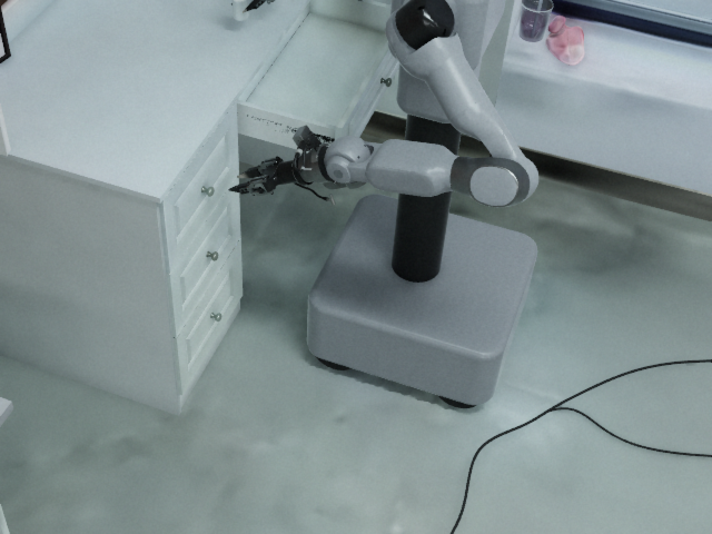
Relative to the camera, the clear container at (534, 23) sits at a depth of 3.29 m.
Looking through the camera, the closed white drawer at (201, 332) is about 2.74 m away.
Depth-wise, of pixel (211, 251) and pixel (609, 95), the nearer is pixel (211, 251).
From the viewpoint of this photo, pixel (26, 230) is 2.47 m away.
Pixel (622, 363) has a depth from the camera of 2.99 m.
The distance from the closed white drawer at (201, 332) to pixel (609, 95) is 1.43 m.
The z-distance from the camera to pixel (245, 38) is 2.65 m.
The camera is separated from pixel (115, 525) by 2.55 m.
